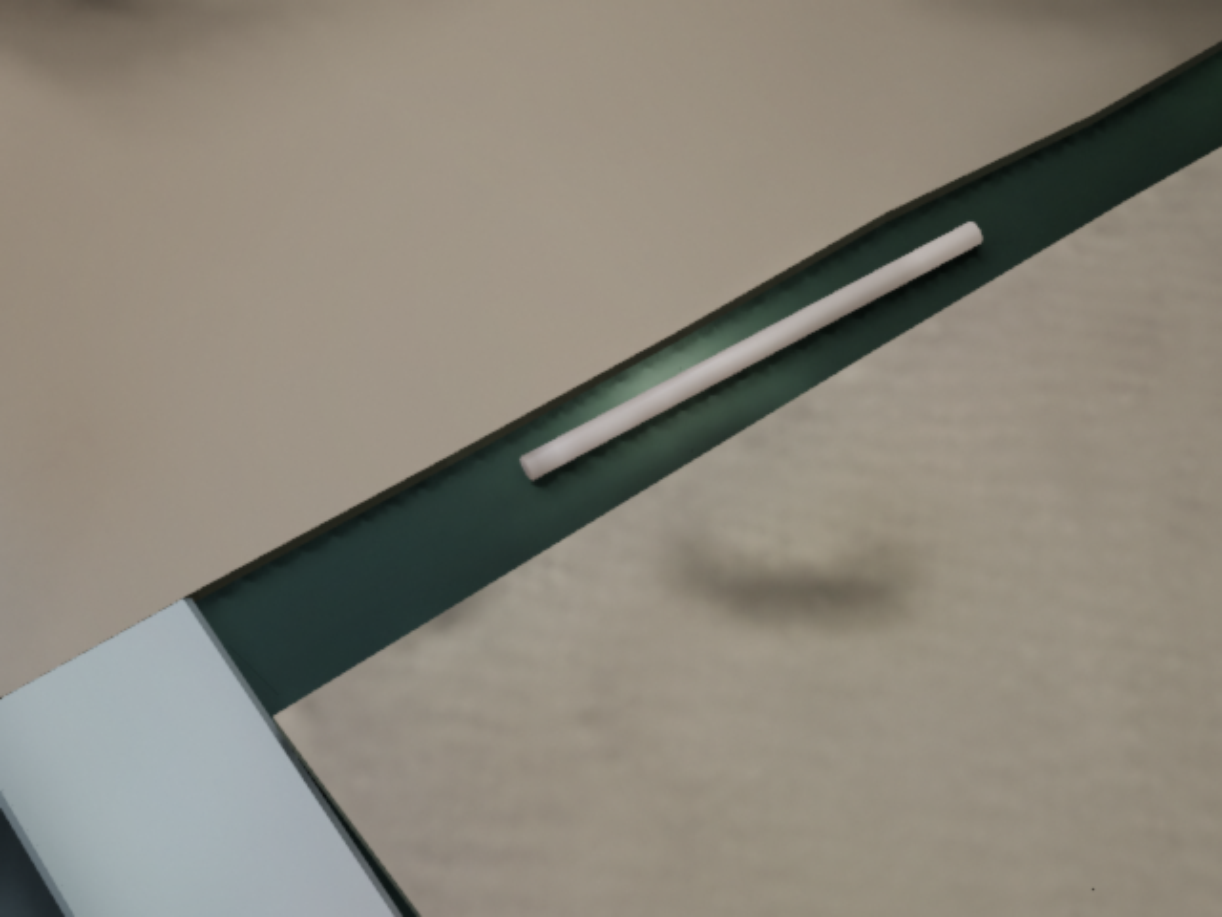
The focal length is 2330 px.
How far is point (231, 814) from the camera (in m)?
0.353
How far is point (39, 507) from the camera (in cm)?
38.0
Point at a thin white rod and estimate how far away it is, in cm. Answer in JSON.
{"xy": [655, 405], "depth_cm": 39.3}
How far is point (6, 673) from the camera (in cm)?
36.4
